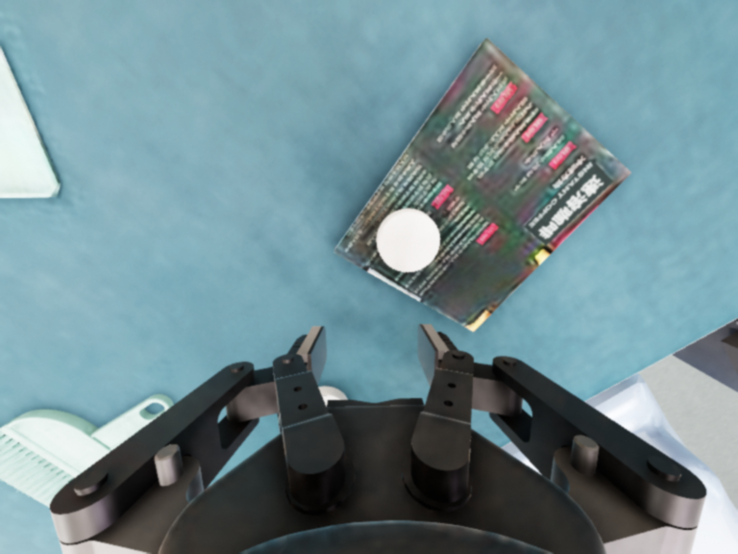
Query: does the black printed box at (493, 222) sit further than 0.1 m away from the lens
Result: yes
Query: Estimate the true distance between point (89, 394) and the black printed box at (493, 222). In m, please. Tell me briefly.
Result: Around 0.347 m, point to point.
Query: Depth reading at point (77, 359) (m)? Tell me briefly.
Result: That's 0.209 m.
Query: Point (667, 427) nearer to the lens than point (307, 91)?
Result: no
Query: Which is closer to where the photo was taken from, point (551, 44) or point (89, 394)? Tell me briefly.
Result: Point (551, 44), by the look of it.
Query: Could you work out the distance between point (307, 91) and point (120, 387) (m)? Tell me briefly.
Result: It's about 0.272 m.
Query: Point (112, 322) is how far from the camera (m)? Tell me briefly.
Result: Around 0.199 m.
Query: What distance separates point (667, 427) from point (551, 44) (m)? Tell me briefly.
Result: I'd say 0.439 m.
